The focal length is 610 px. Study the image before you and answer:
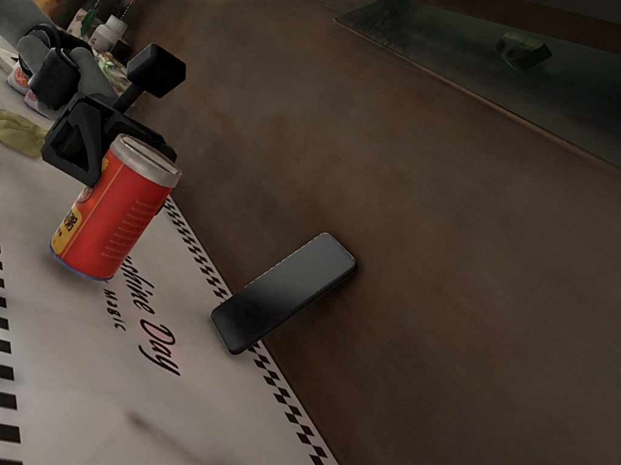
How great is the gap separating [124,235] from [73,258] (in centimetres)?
4.7

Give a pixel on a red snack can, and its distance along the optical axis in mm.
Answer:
[106, 234], 525 mm

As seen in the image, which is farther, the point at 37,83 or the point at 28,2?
the point at 28,2

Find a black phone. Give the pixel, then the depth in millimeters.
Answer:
(310, 262), 664 millimeters

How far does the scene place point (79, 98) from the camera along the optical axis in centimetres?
55.9

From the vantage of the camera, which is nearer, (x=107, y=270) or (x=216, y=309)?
(x=107, y=270)

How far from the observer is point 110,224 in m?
0.522

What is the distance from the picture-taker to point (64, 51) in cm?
63.8

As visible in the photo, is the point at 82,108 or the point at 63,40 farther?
the point at 63,40

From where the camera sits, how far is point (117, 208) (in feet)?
1.703

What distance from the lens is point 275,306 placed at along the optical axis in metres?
0.638

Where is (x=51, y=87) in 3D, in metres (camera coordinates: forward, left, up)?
(0.628, 0.269, 0.151)

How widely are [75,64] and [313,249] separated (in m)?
0.319

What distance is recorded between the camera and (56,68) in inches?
24.53

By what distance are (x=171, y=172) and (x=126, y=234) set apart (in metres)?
0.068

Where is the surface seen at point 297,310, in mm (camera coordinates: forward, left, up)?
(627, 14, -81)

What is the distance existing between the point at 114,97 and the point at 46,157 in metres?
0.113

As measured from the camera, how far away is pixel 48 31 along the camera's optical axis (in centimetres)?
66.5

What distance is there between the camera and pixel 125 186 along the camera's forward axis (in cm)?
51.5
